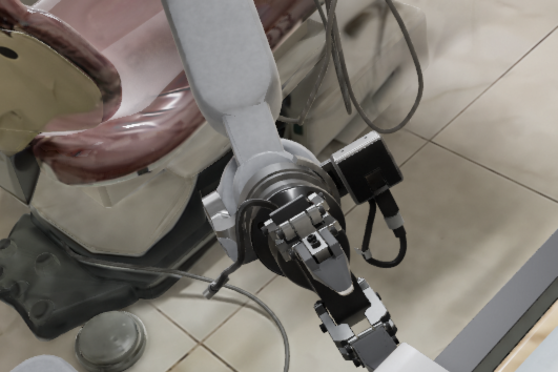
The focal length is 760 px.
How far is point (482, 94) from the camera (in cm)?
187.6
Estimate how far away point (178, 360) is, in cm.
147.9
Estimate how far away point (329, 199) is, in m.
0.539
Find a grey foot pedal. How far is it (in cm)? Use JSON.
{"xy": [120, 351], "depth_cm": 147.1}
